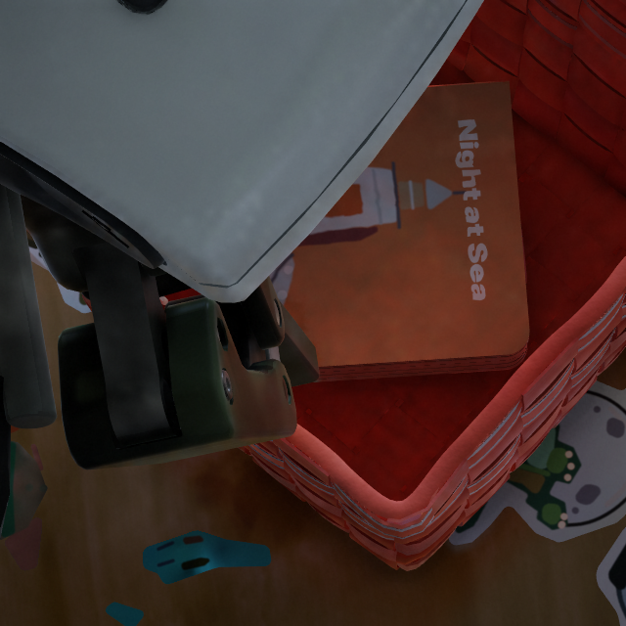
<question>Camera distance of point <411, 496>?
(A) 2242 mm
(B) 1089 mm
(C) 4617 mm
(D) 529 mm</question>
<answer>D</answer>
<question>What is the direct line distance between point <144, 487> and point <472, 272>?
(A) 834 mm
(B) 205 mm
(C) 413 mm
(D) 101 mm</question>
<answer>D</answer>
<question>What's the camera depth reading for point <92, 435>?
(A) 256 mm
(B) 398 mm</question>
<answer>B</answer>
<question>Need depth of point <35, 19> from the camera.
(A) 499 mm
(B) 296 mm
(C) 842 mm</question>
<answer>B</answer>
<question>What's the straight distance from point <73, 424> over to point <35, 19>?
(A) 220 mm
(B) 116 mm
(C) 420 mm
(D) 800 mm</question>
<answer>B</answer>
